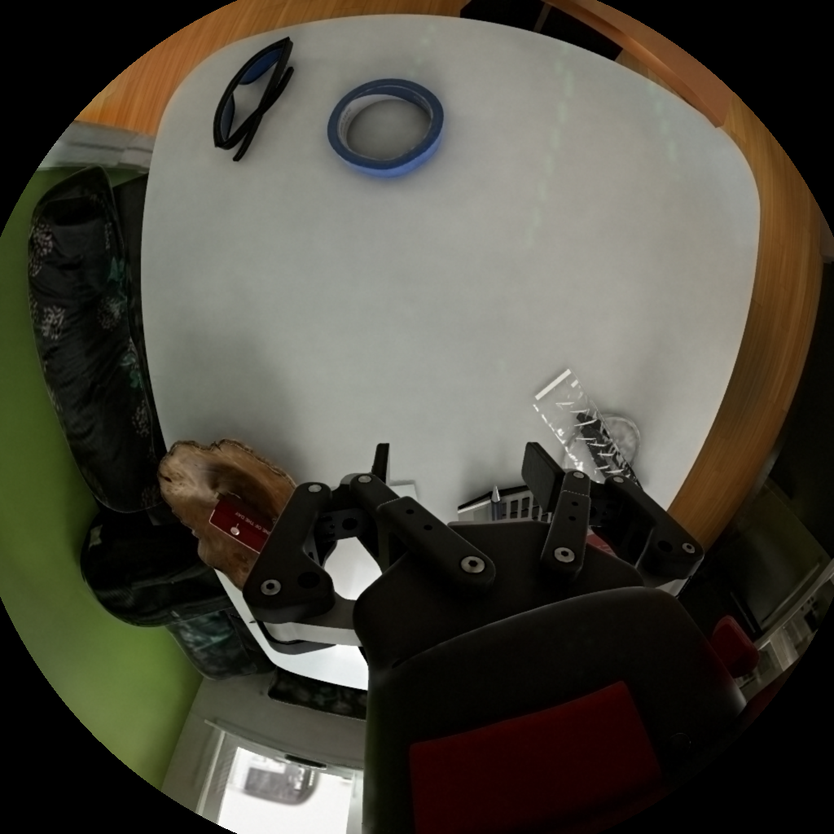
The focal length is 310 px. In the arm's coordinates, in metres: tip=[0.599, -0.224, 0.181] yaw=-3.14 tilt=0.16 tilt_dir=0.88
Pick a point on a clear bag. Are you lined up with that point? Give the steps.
Clear bag: pixel (603, 451)
Spot straight below the gripper: (449, 374)
Error right in the image ≈ 0.177 m
Error up in the image ≈ -0.067 m
Image right, in the arm's axes = (cos(yaw), sin(yaw)) = (cos(-3.14), sin(-3.14)) = (-1.000, -0.002)
Image up, in the arm's axes = (-sin(yaw), cos(yaw)) = (0.002, -1.000)
Move = error right × image right + error up × image up = 0.177 × (-1.000, -0.002) + (-0.067) × (0.002, -1.000) = (-0.177, 0.067) m
Target = tip + move = (0.599, -0.224) + (-0.177, 0.067) = (0.422, -0.157) m
Distance to move = √((-0.177)² + 0.067²) = 0.189 m
Lined up (within 0.02 m)? 0.189 ≥ 0.02, so no
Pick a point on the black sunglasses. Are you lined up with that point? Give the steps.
Black sunglasses: pixel (221, 142)
Spot straight below the gripper: (449, 374)
Error right in the image ≈ -0.220 m
Error up in the image ≈ 0.241 m
Image right, in the arm's axes = (cos(yaw), sin(yaw)) = (cos(-3.14), sin(-3.14)) = (-1.000, -0.002)
Image up, in the arm's axes = (-sin(yaw), cos(yaw)) = (0.002, -1.000)
Move = error right × image right + error up × image up = -0.220 × (-1.000, -0.002) + 0.241 × (0.002, -1.000) = (0.220, -0.241) m
Target = tip + move = (0.599, -0.224) + (0.220, -0.241) = (0.819, -0.465) m
Distance to move = √(0.220² + (-0.241)²) = 0.326 m
Lined up (within 0.02 m)? 0.326 ≥ 0.02, so no
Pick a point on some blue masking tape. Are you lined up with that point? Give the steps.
Blue masking tape: pixel (399, 87)
Spot straight below the gripper: (449, 374)
Error right in the image ≈ -0.053 m
Error up in the image ≈ 0.266 m
Image right, in the arm's axes = (cos(yaw), sin(yaw)) = (cos(-3.14), sin(-3.14)) = (-1.000, -0.002)
Image up, in the arm's axes = (-sin(yaw), cos(yaw)) = (0.002, -1.000)
Move = error right × image right + error up × image up = -0.053 × (-1.000, -0.002) + 0.266 × (0.002, -1.000) = (0.054, -0.266) m
Target = tip + move = (0.599, -0.224) + (0.054, -0.266) = (0.653, -0.490) m
Distance to move = √(0.054² + (-0.266)²) = 0.271 m
Lined up (within 0.02 m)? 0.271 ≥ 0.02, so no
